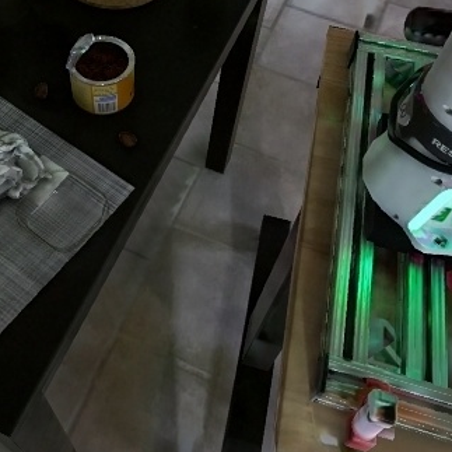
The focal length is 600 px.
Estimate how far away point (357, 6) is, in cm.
201.1
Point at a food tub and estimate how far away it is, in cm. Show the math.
Location: (109, 95)
Edge pixels: (100, 35), (100, 114)
Size in pixels = 114 - 35 = 79 px
True size ≈ 10.4 cm
Distance = focal length · true size / size in pixels = 600 · 10.4 / 79 = 79.0 cm
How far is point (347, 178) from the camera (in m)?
0.704
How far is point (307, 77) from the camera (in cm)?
182.1
